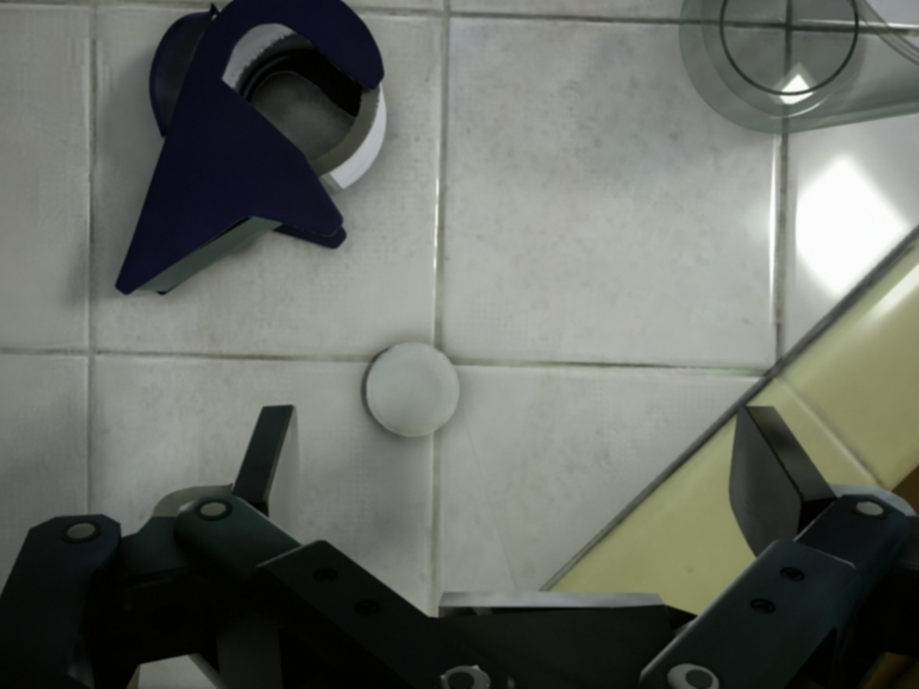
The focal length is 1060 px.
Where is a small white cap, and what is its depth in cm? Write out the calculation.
Position in the image: (395, 385)
Edges: (379, 356), (445, 422)
Span in the image = √((445 − 379)² + (422 − 356)²) = 93 px
Physical span ≈ 2.9 cm
Distance = focal length × physical span ÷ span in the image = 1060 × 2.9 ÷ 93 = 33.1 cm
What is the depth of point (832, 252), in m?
0.339
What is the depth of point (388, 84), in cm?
33.2
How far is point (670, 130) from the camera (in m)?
0.336
